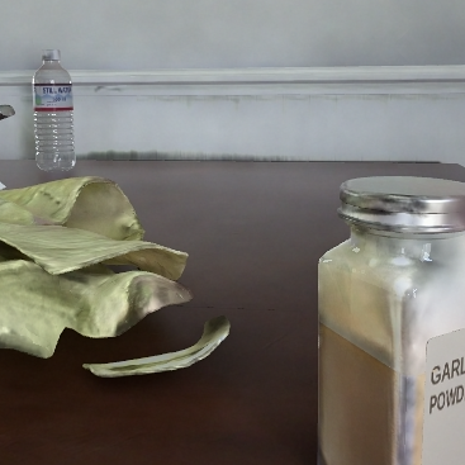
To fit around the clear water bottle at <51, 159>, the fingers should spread 6.1 cm.
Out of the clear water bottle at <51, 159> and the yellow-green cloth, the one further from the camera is the clear water bottle.
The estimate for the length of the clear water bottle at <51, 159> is 17.9 cm.
